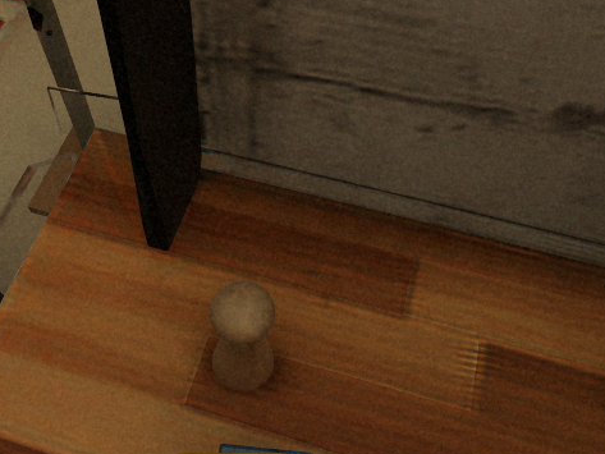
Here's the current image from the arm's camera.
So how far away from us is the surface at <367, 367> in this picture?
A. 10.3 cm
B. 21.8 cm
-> B.
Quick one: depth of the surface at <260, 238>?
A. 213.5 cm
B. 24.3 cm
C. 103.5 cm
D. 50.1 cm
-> B.
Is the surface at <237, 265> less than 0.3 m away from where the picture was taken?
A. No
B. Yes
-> B.
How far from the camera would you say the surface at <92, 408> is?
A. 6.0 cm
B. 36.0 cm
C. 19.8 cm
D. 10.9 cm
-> C.
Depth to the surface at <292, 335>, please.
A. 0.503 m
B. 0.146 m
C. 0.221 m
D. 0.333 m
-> C.
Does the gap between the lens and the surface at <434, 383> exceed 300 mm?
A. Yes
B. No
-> B.
